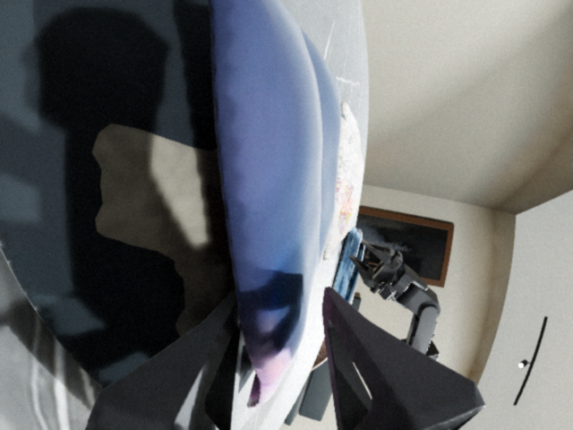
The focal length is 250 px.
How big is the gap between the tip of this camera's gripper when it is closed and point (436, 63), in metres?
1.713

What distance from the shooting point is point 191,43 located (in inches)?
2.44

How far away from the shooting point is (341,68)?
1.348 ft

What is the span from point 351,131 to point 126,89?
43.4 cm

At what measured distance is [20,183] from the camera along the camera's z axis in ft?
0.107

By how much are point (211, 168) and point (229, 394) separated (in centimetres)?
8.1

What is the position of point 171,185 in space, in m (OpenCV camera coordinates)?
(-0.032, -0.008, 0.064)

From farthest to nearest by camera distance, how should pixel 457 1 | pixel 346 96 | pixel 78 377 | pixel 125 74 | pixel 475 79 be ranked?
pixel 475 79 > pixel 457 1 > pixel 346 96 > pixel 78 377 > pixel 125 74

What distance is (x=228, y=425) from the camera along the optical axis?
0.065 meters

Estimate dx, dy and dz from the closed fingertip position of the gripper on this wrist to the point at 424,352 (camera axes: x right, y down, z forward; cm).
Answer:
(34.8, 30.7, 38.6)

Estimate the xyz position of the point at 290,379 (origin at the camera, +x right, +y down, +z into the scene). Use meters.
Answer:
(0.009, 0.380, 0.491)

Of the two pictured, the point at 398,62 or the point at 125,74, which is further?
the point at 398,62

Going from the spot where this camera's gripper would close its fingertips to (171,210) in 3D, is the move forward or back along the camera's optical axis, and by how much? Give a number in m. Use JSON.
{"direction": "back", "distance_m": 0.040}

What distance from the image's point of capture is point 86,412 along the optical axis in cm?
6.6

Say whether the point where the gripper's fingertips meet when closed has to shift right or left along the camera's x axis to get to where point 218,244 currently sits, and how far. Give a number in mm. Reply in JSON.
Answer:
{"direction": "left", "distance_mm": 23}

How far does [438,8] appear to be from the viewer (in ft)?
2.550

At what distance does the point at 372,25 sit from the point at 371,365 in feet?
5.134

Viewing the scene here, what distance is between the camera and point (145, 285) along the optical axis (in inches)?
2.69

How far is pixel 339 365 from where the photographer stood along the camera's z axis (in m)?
0.083

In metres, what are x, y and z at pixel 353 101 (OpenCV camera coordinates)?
(0.170, -0.289, 0.577)

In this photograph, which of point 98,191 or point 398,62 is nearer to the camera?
point 98,191

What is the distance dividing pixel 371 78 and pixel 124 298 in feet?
6.213

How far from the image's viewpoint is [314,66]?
113 millimetres

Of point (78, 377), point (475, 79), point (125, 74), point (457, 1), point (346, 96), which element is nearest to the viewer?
point (125, 74)

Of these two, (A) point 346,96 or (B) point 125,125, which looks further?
(A) point 346,96

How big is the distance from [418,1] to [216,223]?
56.80 inches

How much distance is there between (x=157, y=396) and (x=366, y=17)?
1.557 metres
